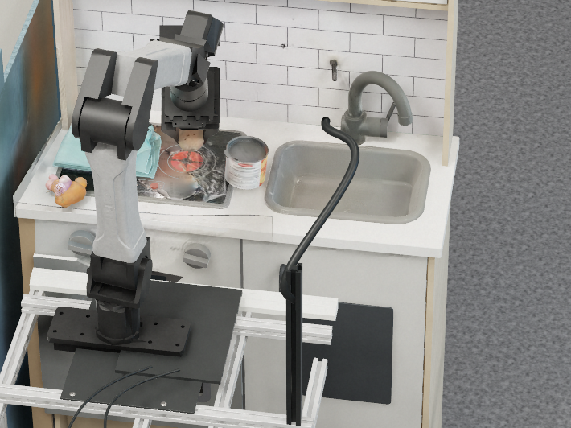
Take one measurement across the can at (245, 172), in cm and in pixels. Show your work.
Real size ~ 6.2 cm
Edge pixels: (225, 173), (265, 172)
Apparent size = sqrt((265 - 225)**2 + (173 - 172)**2) = 40 px
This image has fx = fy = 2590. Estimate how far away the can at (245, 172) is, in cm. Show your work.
Distance from the camera = focal length * real size / apparent size = 2590 * 6.2 / 40 = 401.4 cm
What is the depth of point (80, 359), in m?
3.717
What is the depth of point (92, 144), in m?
3.537
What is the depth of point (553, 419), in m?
4.484
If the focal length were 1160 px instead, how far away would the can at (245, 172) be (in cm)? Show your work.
Distance from the camera = focal length * real size / apparent size = 1160 * 6.2 / 40 = 179.8 cm
